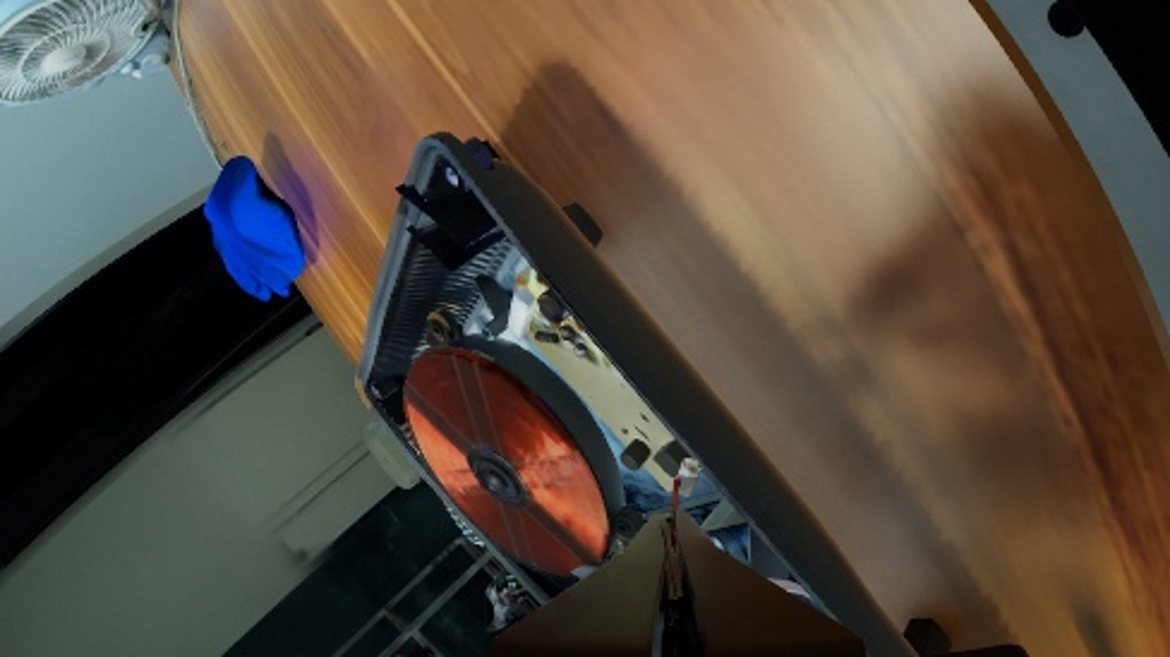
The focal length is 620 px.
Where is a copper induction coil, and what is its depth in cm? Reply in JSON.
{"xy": [528, 425], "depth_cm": 27.1}
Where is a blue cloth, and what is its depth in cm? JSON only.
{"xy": [255, 209], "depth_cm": 38.5}
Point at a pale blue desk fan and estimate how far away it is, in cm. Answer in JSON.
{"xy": [56, 44], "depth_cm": 29.5}
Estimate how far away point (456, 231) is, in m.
0.201
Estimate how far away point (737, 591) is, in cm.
9.0
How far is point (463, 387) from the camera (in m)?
0.281
